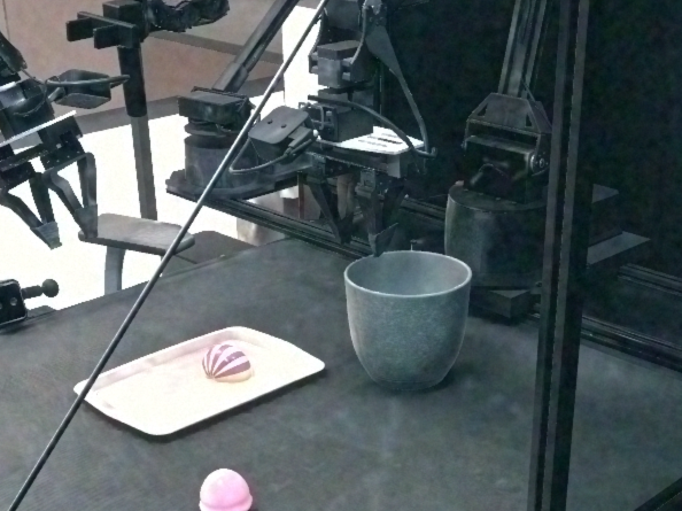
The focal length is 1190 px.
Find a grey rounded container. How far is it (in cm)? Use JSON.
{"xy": [401, 324], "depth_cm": 112.1}
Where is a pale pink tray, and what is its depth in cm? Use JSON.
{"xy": [159, 405], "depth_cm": 114.2}
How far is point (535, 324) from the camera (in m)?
1.328
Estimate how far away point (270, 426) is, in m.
1.114
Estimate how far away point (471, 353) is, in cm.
125.9
